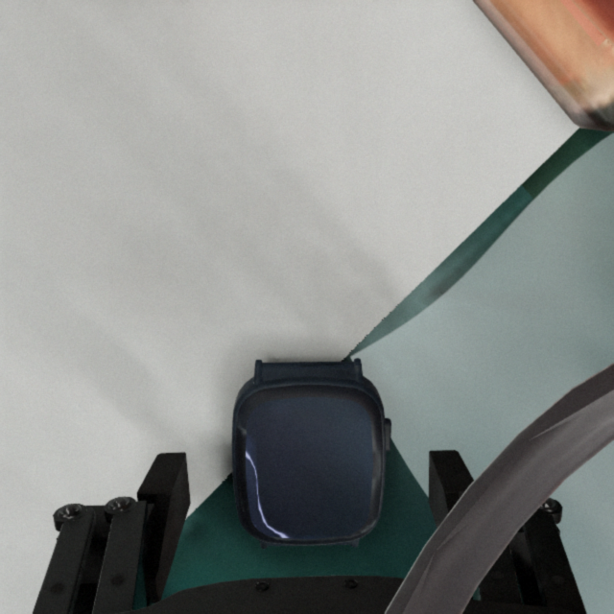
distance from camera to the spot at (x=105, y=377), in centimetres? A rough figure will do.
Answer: approx. 18 centimetres
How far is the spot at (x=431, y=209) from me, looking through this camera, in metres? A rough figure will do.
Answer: approx. 0.17 metres
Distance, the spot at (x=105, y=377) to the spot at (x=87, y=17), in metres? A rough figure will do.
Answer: approx. 0.09 metres
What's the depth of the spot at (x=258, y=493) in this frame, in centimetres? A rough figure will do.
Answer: approx. 17 centimetres
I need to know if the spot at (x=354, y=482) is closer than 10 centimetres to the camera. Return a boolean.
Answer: false
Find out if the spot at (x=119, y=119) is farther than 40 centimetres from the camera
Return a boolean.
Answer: false
